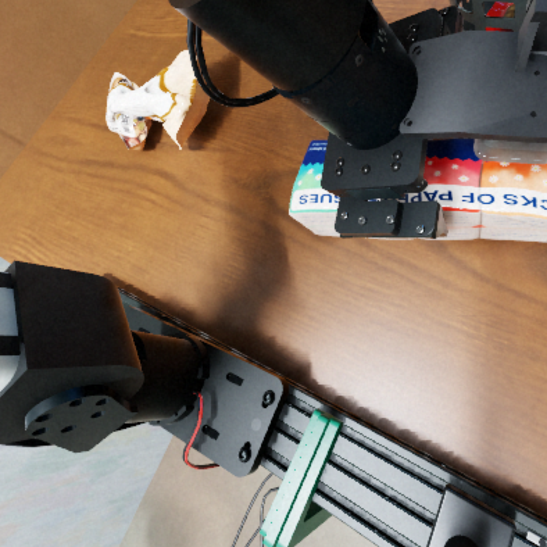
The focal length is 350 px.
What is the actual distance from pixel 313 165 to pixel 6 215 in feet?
1.785

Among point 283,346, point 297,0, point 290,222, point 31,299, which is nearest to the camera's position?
point 297,0

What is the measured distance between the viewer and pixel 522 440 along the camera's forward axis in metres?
0.209

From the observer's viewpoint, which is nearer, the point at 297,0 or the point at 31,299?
the point at 297,0

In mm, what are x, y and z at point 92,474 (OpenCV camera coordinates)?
(-410, 500, 1119)

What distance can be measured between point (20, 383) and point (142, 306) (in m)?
0.218

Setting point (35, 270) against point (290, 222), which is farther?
point (290, 222)

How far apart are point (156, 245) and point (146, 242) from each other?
1.7 cm

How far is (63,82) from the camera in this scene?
2.344 ft

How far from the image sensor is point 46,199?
2.039 feet

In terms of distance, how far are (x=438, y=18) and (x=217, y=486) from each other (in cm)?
126.1

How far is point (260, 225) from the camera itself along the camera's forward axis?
0.393 metres

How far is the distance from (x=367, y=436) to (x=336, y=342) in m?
0.080

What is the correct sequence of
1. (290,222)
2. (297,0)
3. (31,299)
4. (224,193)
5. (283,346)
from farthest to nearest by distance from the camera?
1. (224,193)
2. (290,222)
3. (283,346)
4. (31,299)
5. (297,0)

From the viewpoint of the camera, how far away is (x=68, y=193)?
598mm

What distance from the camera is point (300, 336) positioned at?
0.326 m

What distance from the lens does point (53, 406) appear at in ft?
0.699

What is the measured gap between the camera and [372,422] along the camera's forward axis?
0.886 feet

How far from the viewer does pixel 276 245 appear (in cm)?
37.3

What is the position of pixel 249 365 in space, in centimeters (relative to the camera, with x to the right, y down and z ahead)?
(-0.9, 7.0, 30.0)

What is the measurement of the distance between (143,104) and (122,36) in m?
0.320

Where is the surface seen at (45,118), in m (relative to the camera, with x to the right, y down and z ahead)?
(-0.362, -0.277, 0.719)

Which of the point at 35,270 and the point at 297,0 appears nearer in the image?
the point at 297,0
